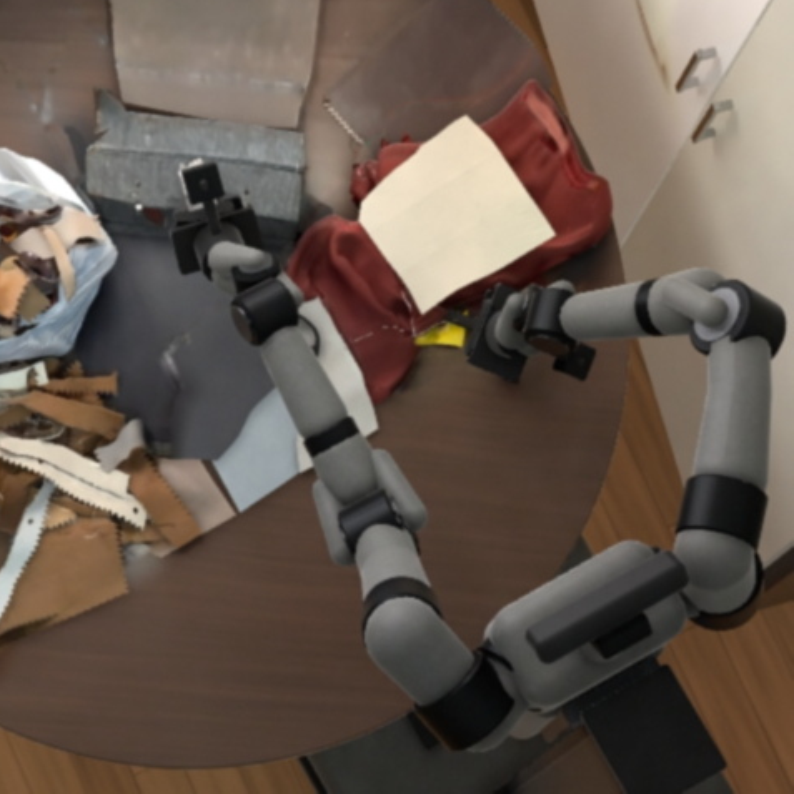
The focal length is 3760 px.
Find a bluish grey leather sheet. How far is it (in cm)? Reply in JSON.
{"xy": [248, 478], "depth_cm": 450.3}
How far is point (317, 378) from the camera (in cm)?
425.5
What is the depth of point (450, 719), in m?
3.974
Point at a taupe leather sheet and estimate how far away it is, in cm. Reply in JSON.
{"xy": [212, 14], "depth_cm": 460.2}
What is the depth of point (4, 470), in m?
4.452
